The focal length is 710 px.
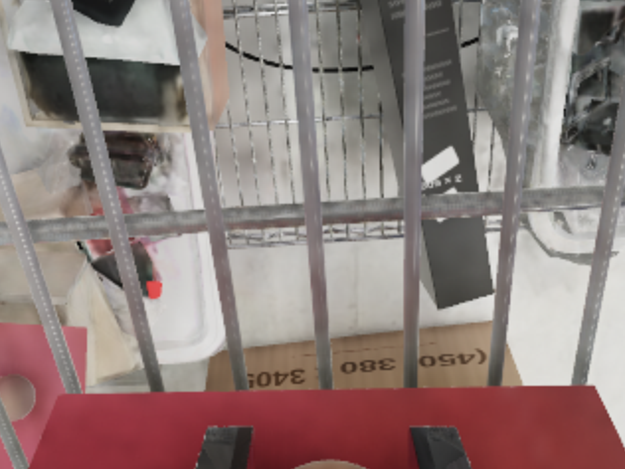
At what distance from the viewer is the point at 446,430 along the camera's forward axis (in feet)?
0.362

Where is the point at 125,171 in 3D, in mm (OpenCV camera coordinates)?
(-144, -49, 550)

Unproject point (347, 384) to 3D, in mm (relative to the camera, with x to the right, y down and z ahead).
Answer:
(49, 212, 1002)

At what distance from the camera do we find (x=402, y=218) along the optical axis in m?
0.147

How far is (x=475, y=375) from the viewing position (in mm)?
985

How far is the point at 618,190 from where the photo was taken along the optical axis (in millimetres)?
141

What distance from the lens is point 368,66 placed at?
2.818 feet

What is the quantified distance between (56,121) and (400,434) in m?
0.441

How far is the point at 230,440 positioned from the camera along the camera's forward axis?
0.107 meters

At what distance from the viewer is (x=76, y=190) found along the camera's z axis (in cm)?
56.7

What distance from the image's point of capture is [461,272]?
0.721 meters

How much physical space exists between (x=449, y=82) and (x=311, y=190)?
52.7cm

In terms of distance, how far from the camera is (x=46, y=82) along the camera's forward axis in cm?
49.2

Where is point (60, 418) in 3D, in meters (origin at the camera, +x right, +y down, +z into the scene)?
(-0.053, 0.038, 0.148)

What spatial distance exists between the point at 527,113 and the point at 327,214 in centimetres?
4.3
